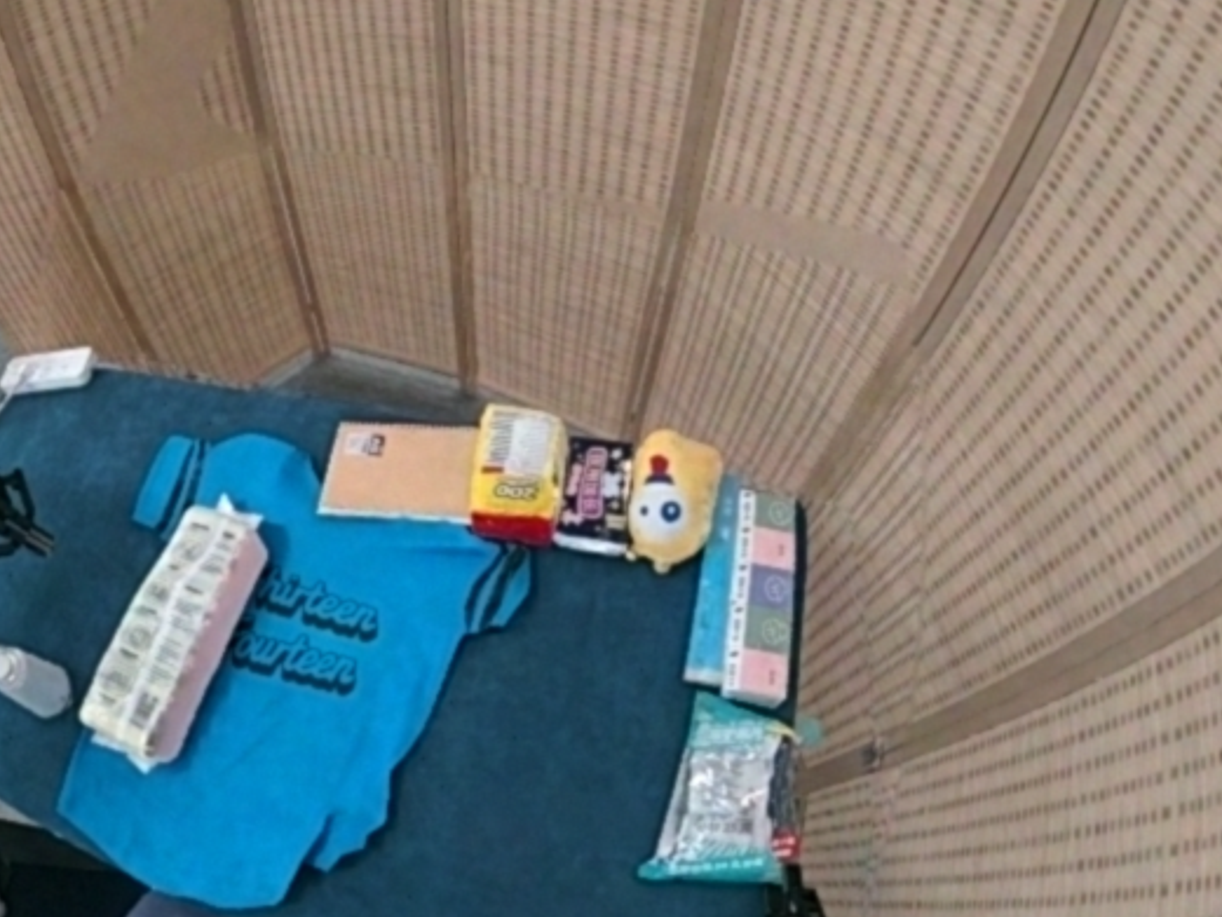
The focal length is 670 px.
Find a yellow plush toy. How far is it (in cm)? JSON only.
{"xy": [679, 526], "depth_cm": 77.0}
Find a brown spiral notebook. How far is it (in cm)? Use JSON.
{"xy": [395, 458], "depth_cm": 89.7}
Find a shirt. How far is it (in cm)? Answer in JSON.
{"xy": [306, 772], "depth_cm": 70.0}
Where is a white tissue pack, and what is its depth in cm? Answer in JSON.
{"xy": [214, 592], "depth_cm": 72.5}
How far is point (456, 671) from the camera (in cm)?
77.3
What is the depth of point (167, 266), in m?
1.40
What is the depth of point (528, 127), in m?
1.13
